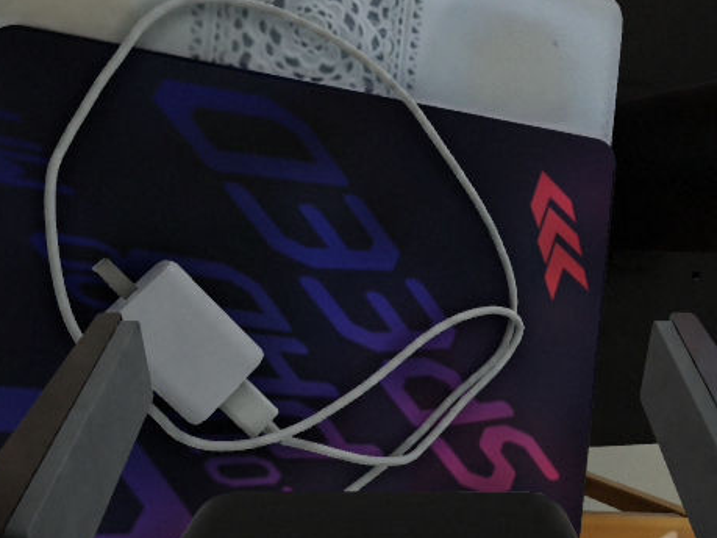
> From this vantage point, how far off is the white charging cable near (494, 366) in inches? Answer in JSON.
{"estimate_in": 15}
> What distance is the white charger plug near (196, 374) from the camera at in inches? Answer in JSON.
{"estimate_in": 12}
> Check: pixel (142, 91) nearer than 30 in to camera? Answer in JSON.
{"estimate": true}
